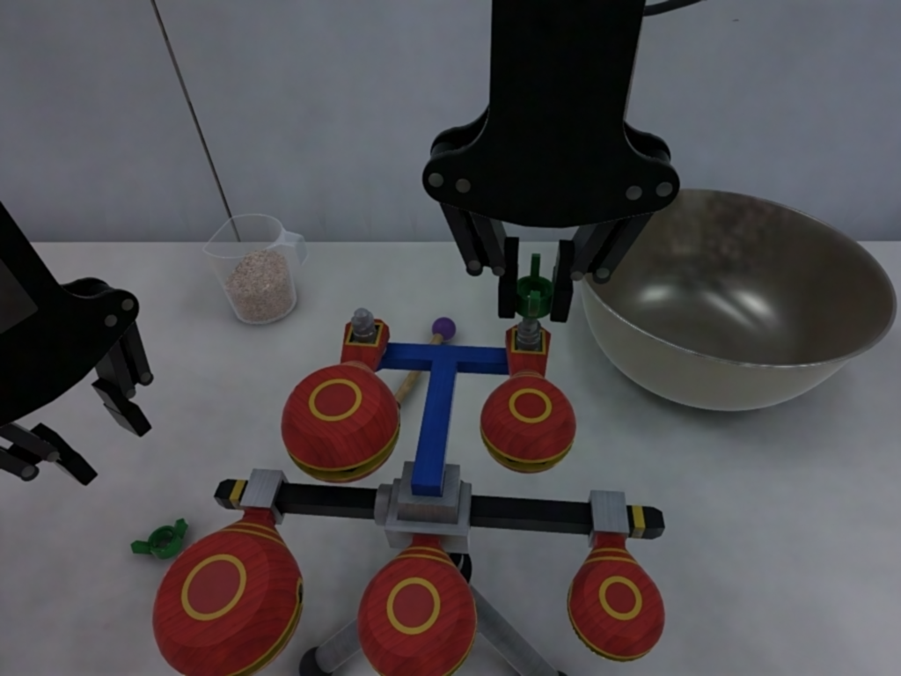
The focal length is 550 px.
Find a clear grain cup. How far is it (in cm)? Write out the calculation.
Position in the image: (261, 285)
Edges: (238, 215), (288, 312)
Size in pixels = √((288 - 238)² + (312 - 215)²) = 109 px
True size ≈ 9.9 cm
Depth = focal length × true size / size in pixels = 550 × 9.9 / 109 = 50.0 cm
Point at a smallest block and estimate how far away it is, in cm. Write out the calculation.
Position in the image: (609, 574)
Edges: (568, 591), (640, 565)
Size in pixels = √((640 - 568)² + (591 - 565)²) = 77 px
True size ≈ 2.9 cm
Depth = focal length × true size / size in pixels = 550 × 2.9 / 77 = 20.7 cm
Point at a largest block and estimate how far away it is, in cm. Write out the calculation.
Position in the image: (231, 616)
Edges: (196, 542), (296, 628)
Size in pixels = √((296 - 196)² + (628 - 542)²) = 132 px
True size ≈ 5.2 cm
Depth = focal length × true size / size in pixels = 550 × 5.2 / 132 = 21.7 cm
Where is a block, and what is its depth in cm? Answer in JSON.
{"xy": [425, 594], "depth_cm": 20.2}
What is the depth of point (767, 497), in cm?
37.2
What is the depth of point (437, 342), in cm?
47.3
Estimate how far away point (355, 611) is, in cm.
32.7
